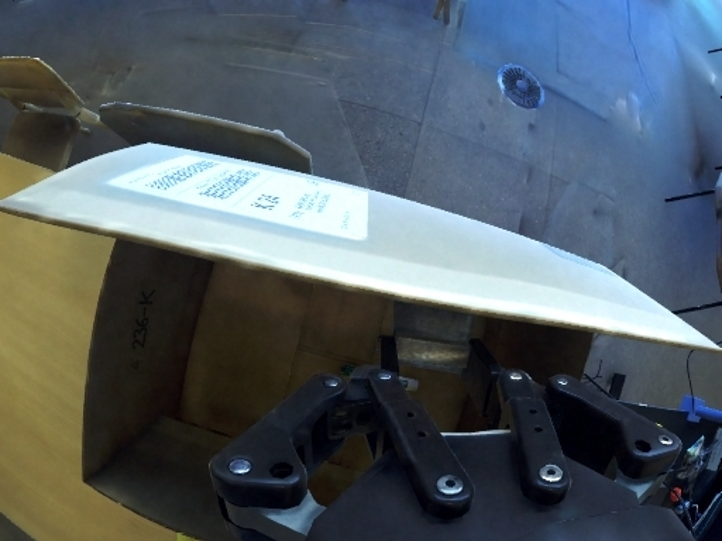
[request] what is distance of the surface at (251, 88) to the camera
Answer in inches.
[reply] 50.3 in
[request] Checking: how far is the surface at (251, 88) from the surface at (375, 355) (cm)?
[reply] 125.2 cm
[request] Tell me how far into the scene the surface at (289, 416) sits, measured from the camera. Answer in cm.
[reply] 9.4 cm
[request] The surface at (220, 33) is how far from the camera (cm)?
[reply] 128.2 cm
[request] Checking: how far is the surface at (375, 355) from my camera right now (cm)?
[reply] 52.5 cm
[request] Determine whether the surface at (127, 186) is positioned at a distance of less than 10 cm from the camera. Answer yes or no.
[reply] No
